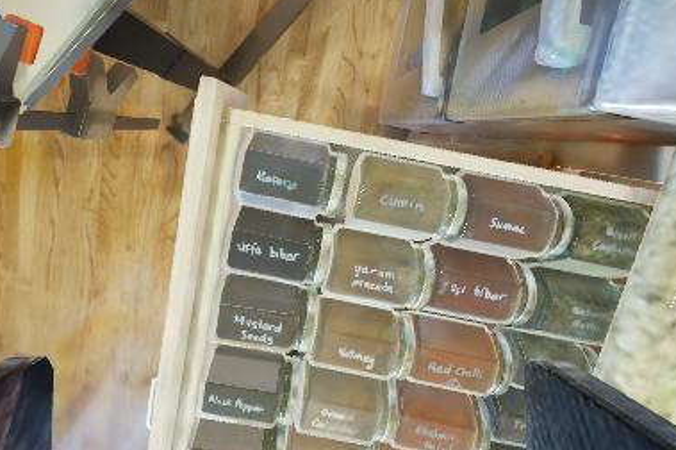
In the gripper's forward direction, the gap from the tips to the spice jar at (238, 300) measures 0.27 meters.
Aligning the claw with the spot at (557, 79) in the gripper's own frame takes 0.23 meters to the right and 0.14 meters up.
From the current fingertip position, the spot at (216, 240) is reached by moving 0.08 meters to the left, 0.00 meters up and 0.24 meters forward.
Aligning the TCP with the spice jar at (238, 300) requires a shift to the left.
